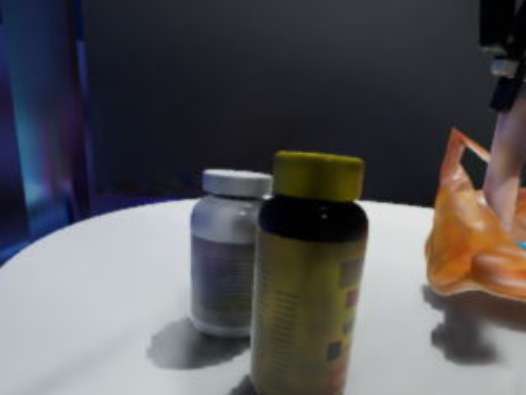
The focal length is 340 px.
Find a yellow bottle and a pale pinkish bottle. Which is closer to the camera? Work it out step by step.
Yellow bottle: pixel (302, 258), depth ≈ 13.4 cm
Pale pinkish bottle: pixel (513, 128), depth ≈ 28.6 cm
Depths: 13.4 < 28.6
Answer: yellow bottle
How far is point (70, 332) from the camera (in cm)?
20.1
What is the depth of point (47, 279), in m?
0.27
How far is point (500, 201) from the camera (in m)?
0.30
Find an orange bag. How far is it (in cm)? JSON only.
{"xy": [467, 244], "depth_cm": 28.8}
